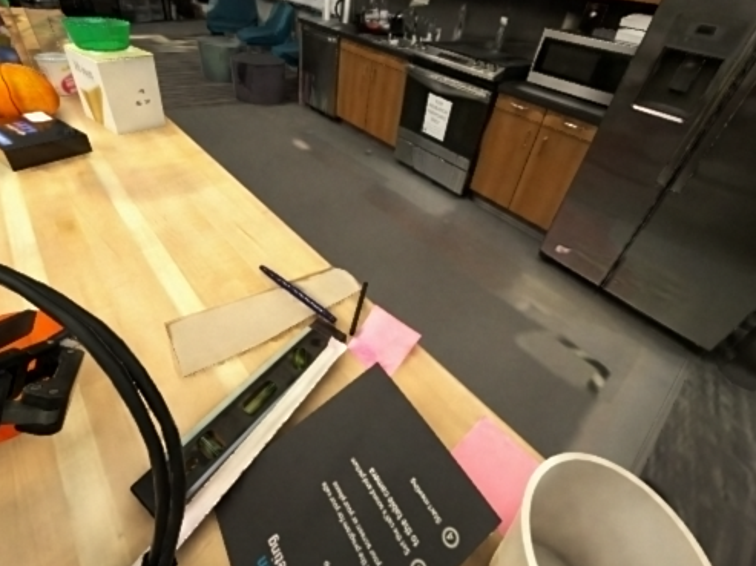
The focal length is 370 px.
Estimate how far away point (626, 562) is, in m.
0.237
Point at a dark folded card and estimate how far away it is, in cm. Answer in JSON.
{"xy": [404, 510], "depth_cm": 26.5}
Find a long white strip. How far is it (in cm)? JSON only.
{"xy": [298, 391], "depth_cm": 35.0}
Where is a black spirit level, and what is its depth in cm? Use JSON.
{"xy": [264, 390], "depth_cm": 35.6}
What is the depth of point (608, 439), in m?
1.418
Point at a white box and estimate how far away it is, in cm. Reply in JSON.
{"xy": [123, 100], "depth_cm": 78.6}
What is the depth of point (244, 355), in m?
0.401
